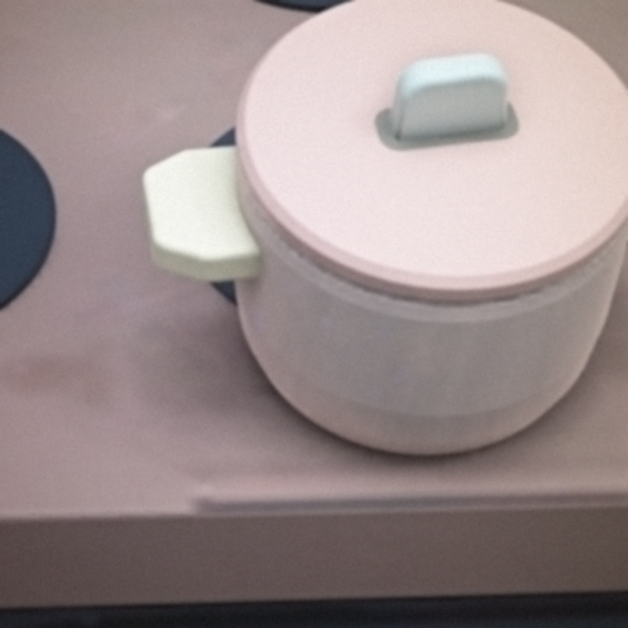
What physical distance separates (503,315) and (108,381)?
4.65 inches

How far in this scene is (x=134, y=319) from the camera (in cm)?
63.2

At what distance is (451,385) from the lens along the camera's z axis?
567 millimetres

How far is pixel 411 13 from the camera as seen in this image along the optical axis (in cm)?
59.4

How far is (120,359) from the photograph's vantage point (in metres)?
0.621

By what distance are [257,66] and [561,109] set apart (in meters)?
0.075

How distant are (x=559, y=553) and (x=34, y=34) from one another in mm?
235

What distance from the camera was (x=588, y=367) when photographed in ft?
2.053

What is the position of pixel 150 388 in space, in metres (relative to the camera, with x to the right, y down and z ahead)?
(-0.042, 0.019, 0.614)

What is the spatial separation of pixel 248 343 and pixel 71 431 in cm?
5.5

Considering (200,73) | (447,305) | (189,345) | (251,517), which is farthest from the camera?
(200,73)

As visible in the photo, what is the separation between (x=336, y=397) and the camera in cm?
58.0

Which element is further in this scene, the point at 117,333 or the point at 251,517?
the point at 117,333

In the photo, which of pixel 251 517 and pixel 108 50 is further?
pixel 108 50

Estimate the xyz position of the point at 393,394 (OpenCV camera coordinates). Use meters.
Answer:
(0.019, 0.019, 0.571)

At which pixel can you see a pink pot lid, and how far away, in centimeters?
(459,92), 55.6 centimeters

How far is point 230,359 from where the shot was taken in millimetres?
623

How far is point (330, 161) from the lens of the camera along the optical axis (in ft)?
1.835
